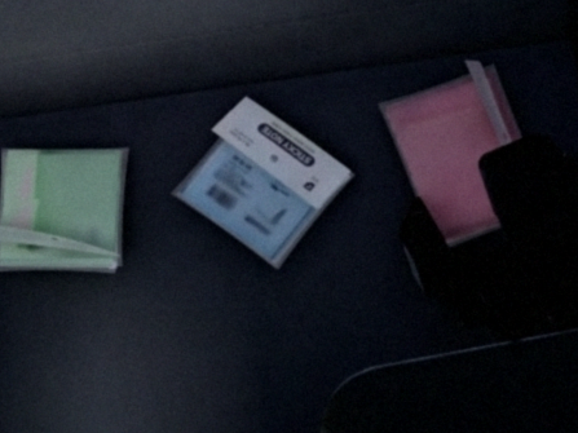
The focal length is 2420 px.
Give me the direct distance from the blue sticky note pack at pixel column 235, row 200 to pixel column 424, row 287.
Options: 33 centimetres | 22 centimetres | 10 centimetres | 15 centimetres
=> 15 centimetres
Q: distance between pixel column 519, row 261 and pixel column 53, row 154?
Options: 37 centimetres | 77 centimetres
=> 37 centimetres
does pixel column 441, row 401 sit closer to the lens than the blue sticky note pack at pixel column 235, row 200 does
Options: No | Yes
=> Yes
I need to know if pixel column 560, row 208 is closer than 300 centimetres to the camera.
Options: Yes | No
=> Yes
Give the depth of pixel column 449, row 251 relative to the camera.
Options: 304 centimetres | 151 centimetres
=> 151 centimetres
